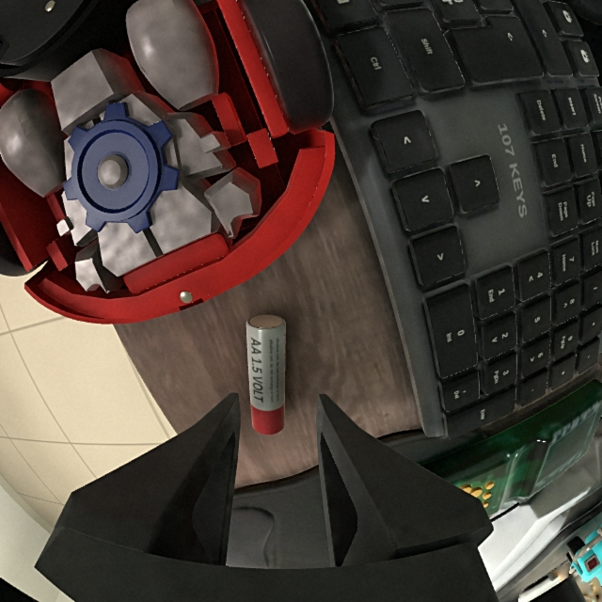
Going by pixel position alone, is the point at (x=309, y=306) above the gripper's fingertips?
yes
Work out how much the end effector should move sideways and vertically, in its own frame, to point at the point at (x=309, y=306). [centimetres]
right 1.3, then up 3.4
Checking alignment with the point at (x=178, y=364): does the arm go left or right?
left
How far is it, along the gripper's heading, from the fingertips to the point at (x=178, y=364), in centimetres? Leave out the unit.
1.5
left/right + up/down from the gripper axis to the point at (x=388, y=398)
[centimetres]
right 4.9, then down 1.2
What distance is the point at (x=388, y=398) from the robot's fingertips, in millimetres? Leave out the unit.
53
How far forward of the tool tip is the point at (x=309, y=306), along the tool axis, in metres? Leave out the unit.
0.017
